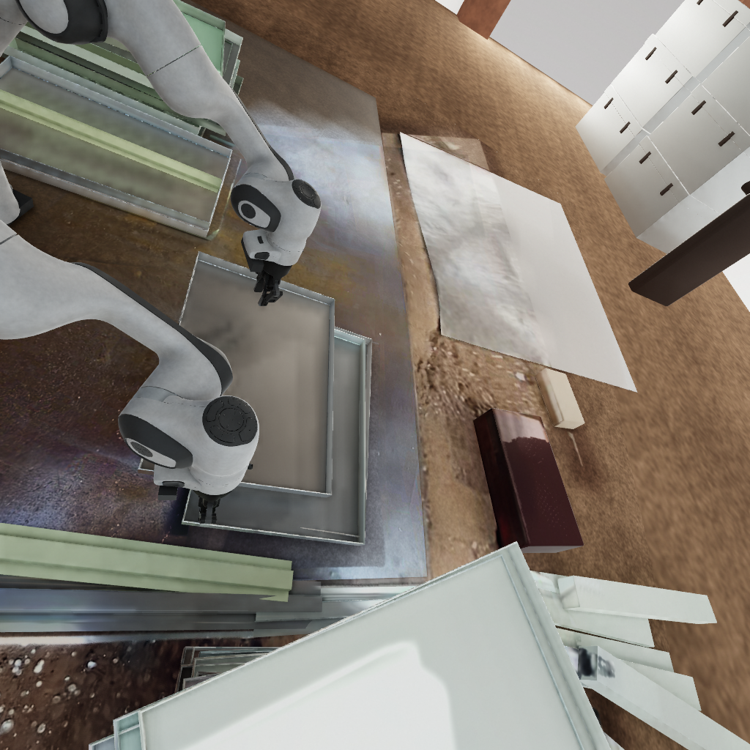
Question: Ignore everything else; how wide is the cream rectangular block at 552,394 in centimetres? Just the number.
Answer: 12.8

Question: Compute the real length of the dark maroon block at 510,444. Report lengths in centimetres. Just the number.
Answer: 42.6

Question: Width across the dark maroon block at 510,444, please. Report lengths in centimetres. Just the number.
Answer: 23.8

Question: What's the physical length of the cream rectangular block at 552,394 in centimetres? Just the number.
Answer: 24.4

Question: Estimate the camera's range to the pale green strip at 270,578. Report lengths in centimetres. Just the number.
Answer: 89.5

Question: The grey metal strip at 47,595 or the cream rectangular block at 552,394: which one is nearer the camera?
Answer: grey metal strip

